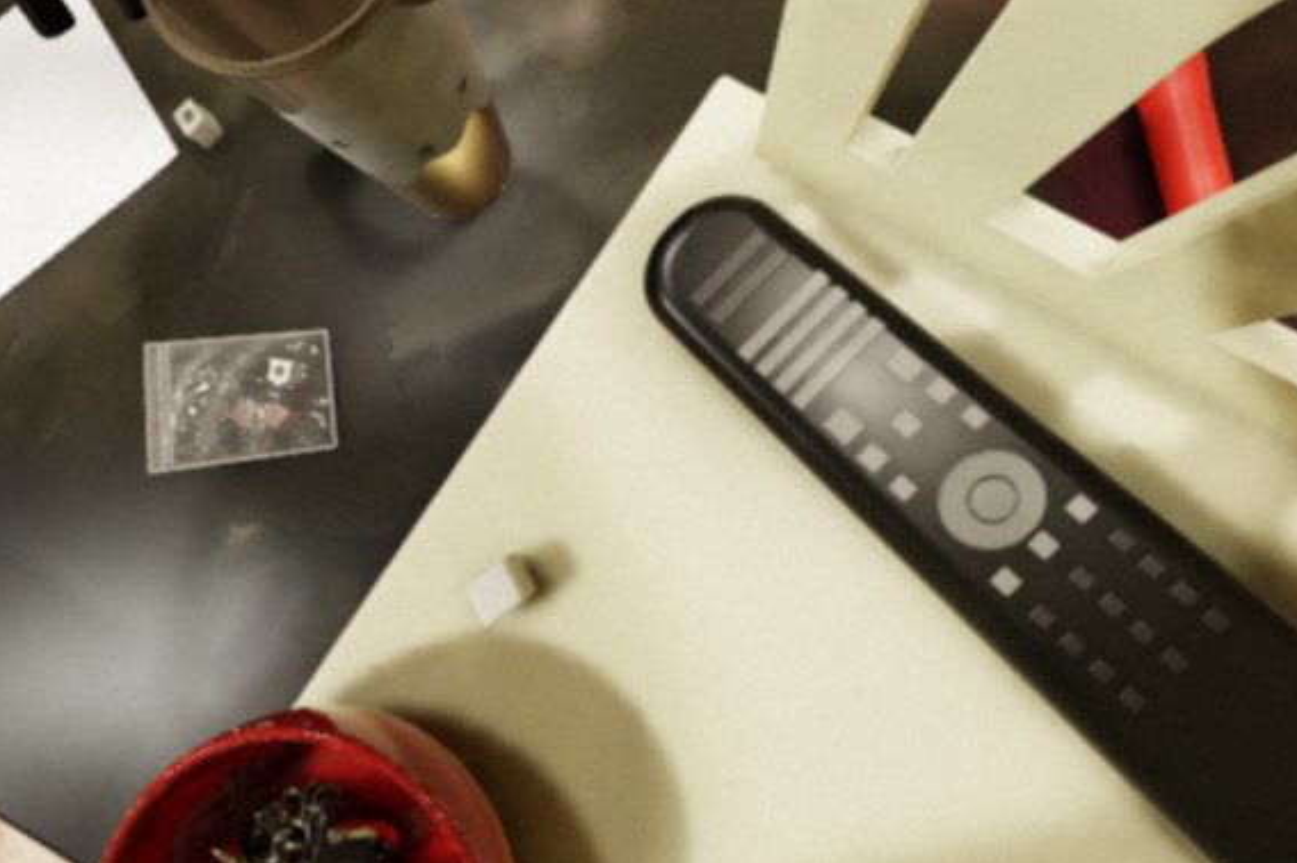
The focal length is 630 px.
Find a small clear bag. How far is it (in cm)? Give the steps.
Pixel: (229, 396)
Edge pixels: (233, 335), (243, 461)
Apparent size = sqrt((243 - 233)^2 + (461 - 335)^2) = 126 px
Physical size: about 6.9 cm
Depth = focal length * physical size / apparent size = 630 * 6.9 / 126 = 34.5 cm
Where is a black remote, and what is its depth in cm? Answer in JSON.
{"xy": [761, 302], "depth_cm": 19.2}
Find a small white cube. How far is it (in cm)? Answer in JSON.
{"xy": [492, 590], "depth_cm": 20.0}
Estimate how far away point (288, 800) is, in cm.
21.2
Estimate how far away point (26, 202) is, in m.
0.387
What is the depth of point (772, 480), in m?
0.206
